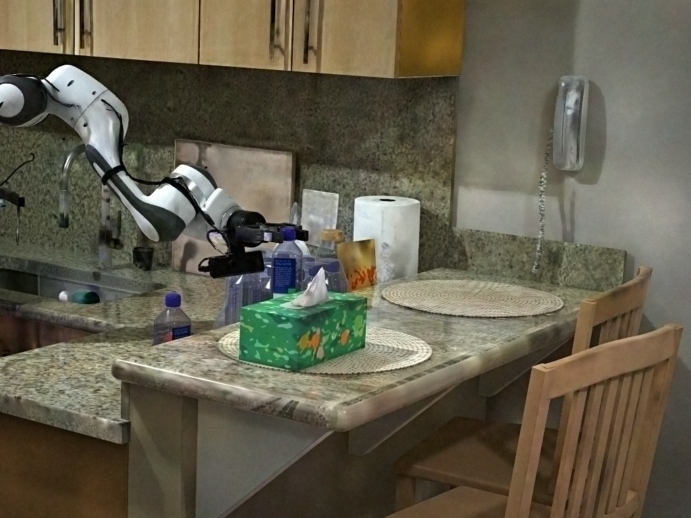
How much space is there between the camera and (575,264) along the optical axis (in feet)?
10.530

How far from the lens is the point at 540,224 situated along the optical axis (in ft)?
10.506

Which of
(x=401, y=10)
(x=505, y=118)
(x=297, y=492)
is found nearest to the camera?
(x=297, y=492)

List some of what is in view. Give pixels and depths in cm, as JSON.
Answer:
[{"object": "wooden chair", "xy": [625, 443], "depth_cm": 237.1}, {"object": "round woven placemat", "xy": [453, 295], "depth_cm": 305.9}, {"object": "green tissue box", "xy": [308, 337], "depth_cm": 238.1}]

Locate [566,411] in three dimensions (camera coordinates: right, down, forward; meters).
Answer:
(0.425, 0.294, 2.673)

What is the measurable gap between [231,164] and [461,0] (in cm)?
79.4

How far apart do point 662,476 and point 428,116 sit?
1.013 m

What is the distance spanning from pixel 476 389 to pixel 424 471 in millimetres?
543

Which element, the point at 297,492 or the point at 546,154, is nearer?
the point at 297,492

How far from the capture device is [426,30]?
315.5cm

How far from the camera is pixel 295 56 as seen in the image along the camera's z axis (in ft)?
10.497

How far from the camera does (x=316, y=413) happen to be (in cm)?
219.9

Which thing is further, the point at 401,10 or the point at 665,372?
the point at 401,10

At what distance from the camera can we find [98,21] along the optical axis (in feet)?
11.533

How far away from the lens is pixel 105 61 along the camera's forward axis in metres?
3.916

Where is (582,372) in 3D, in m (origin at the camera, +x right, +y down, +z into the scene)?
(0.373, 0.179, 2.182)

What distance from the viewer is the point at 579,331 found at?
2637mm

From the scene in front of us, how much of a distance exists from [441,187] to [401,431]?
64.7 centimetres
